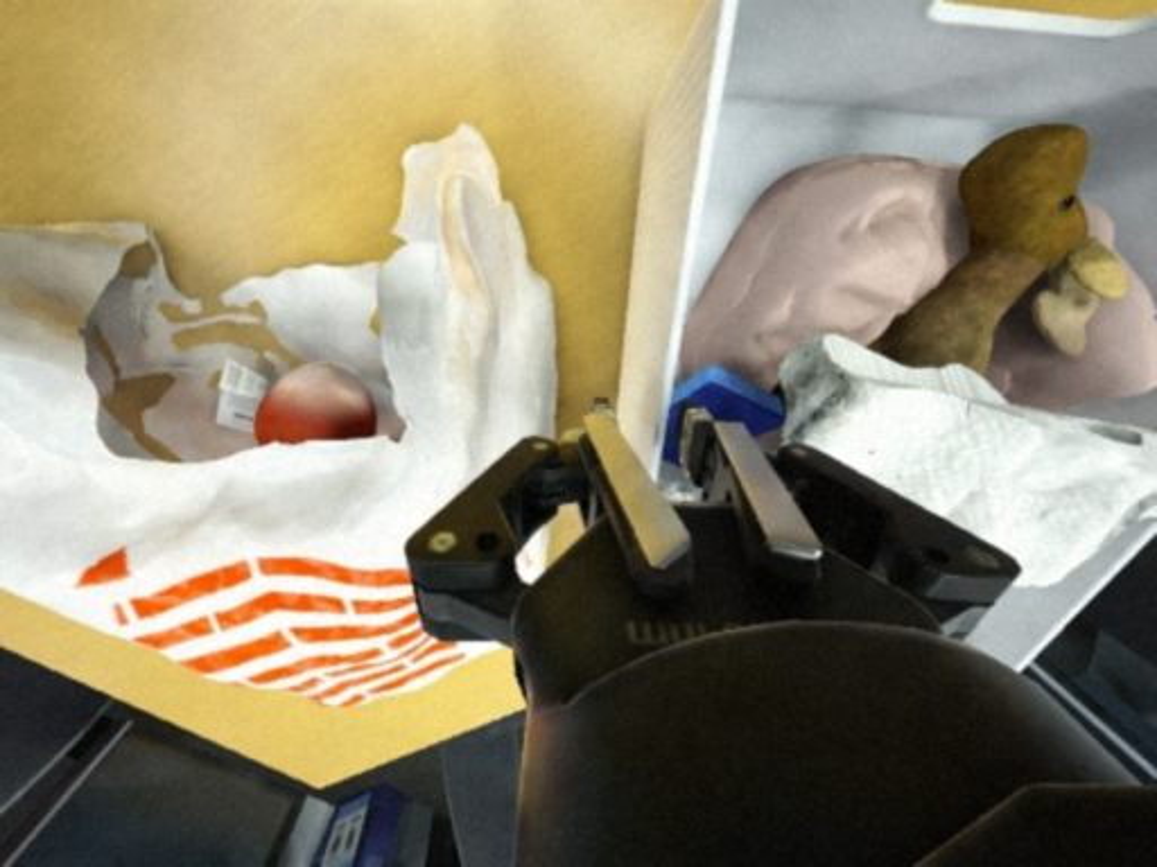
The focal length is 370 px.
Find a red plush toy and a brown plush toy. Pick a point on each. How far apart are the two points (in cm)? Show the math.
Red plush toy: at (328, 409), depth ~ 24.2 cm
Brown plush toy: at (1013, 220), depth ~ 18.5 cm
Offset in the image plane ~ 38.7 cm
Depth offset = 24.2 - 18.5 = 5.7 cm
Distance = sqrt(offset in the image plane**2 + depth offset**2) = sqrt(38.7**2 + 5.7**2) = 39.1 cm
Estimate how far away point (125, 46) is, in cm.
20.7
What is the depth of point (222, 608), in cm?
23.6
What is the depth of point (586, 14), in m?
0.21
